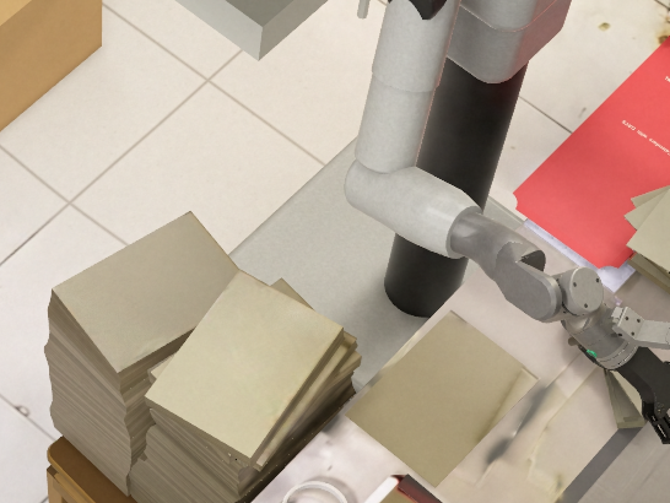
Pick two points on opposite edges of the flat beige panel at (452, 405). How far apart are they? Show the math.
Physical size ≈ 15.8 cm
Opposite edges: (402, 357), (484, 436)
Apparent size = sqrt((484 - 402)^2 + (436 - 357)^2) = 114 px
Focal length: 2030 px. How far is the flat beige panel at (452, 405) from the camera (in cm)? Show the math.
Distance = focal length * physical size / apparent size = 2030 * 15.8 / 114 = 281.4 cm
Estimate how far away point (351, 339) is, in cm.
266.2
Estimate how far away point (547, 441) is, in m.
2.728
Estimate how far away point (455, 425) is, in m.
2.730
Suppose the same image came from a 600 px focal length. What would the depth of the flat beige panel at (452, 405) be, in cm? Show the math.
Distance = focal length * physical size / apparent size = 600 * 15.8 / 114 = 83.2 cm
